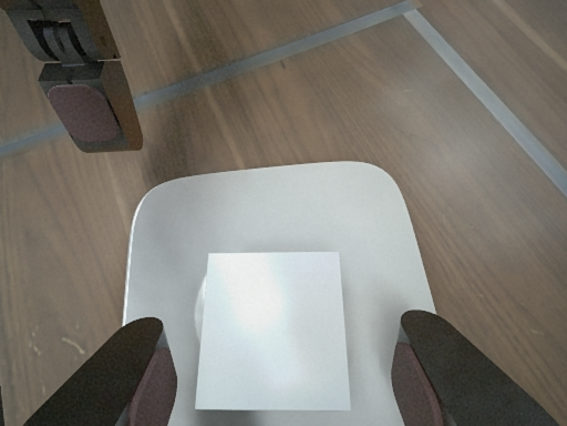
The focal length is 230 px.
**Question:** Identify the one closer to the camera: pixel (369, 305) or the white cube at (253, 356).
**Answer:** white cube at (253, 356)

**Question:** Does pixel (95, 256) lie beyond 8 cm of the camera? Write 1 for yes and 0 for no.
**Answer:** 1

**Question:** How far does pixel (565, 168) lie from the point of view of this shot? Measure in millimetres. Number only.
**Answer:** 207

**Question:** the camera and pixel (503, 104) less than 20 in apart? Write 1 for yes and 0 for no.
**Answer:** 1

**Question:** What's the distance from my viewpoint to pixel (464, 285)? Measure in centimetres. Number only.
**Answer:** 18.0

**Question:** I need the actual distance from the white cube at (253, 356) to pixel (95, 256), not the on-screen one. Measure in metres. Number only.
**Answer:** 0.164

